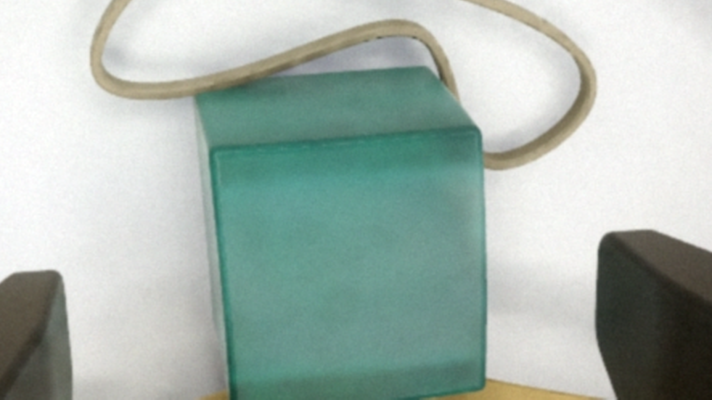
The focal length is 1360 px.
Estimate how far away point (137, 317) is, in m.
0.18
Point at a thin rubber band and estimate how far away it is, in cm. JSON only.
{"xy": [508, 159], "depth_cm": 17.7}
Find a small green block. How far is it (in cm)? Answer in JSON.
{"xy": [354, 241], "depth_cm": 15.5}
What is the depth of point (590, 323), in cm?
19.0
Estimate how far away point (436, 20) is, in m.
0.17
